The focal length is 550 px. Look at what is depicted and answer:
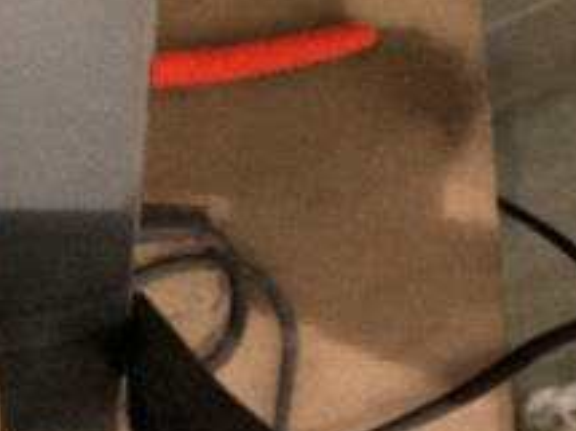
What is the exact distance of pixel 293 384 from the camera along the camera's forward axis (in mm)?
313

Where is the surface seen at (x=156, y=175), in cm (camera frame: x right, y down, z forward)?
(-5.3, -1.6, 21.8)

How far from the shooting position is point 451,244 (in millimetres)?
295

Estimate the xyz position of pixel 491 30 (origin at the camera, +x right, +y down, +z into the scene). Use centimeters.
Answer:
(32.2, -34.2, 115.7)

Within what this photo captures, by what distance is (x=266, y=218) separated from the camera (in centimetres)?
25.1

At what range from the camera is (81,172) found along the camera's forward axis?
0.073 m

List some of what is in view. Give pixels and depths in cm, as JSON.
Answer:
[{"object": "power cable", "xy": [462, 397], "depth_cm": 34.7}, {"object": "red handled pliers", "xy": [346, 38], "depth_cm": 20.1}, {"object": "grey metal strip", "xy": [46, 159], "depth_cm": 7.0}]

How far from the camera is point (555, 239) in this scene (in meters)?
0.406

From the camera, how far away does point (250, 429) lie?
0.069m

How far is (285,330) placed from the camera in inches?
11.27

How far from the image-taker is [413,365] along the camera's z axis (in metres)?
0.344
